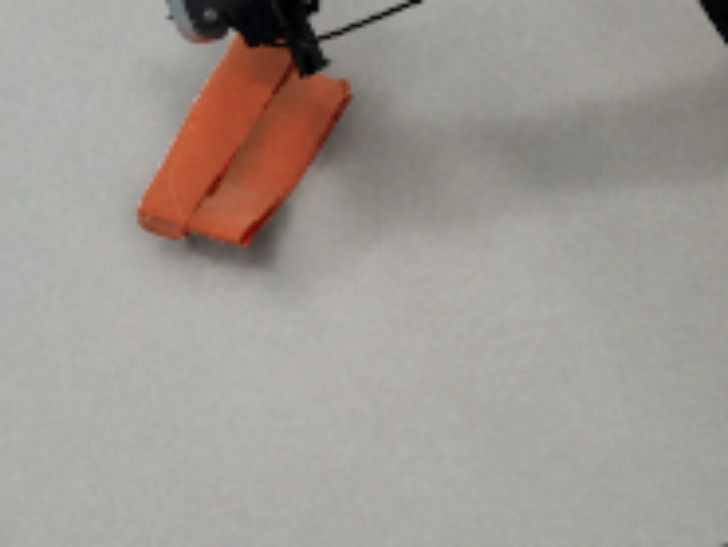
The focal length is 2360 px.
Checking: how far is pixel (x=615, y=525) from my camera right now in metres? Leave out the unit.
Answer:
1.45
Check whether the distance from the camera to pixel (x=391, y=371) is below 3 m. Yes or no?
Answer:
Yes.
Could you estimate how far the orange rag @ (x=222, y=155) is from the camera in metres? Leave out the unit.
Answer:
1.51
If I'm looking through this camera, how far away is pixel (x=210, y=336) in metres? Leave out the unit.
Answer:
1.49
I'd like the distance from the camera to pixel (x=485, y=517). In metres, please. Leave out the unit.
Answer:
1.44
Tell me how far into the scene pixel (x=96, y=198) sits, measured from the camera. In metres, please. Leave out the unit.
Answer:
1.53
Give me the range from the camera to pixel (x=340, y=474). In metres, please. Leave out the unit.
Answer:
1.45
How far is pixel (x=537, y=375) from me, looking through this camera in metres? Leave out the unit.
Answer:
1.49
